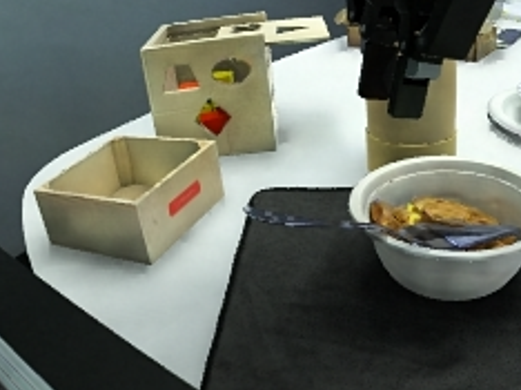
Query: For a 370 millimetres opening, is the open wooden box at x=183, y=183 narrow enough? Reply YES or NO.
Result: YES
Query: Please identify which of the wooden shape sorter box at x=181, y=47 and the open wooden box at x=183, y=183 is nearest the camera.
Result: the open wooden box
Query: Can you estimate how far the metal utensil at x=426, y=239 is from the wooden shape sorter box at x=181, y=47? Don't use digits.
Result: three hundred sixty-eight millimetres
